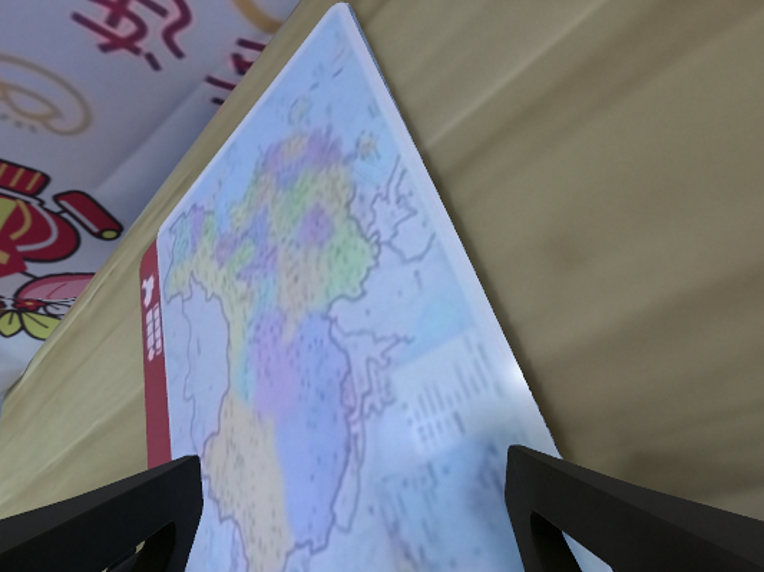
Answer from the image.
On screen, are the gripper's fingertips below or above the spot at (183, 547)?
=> The gripper's fingertips appear above the spot at (183, 547) in the photo.
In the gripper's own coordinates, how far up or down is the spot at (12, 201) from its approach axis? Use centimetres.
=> The TCP, moving up or down in the gripper frame to center on the spot at (12, 201), needs to go 5.7 cm up.
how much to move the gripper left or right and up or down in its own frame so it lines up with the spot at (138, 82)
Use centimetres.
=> The alignment correction needed for the spot at (138, 82) in gripper coordinates is 15.5 cm left and 14.0 cm up.
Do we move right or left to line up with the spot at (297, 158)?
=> Left, no doubt.
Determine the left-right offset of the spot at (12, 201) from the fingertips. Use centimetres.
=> 29.6 cm left to line up with the spot at (12, 201).
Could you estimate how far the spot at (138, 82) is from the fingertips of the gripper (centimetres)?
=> It's 32.3 cm.
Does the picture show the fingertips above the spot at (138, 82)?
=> No.
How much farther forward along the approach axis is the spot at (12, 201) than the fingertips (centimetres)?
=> 29.8 cm more.
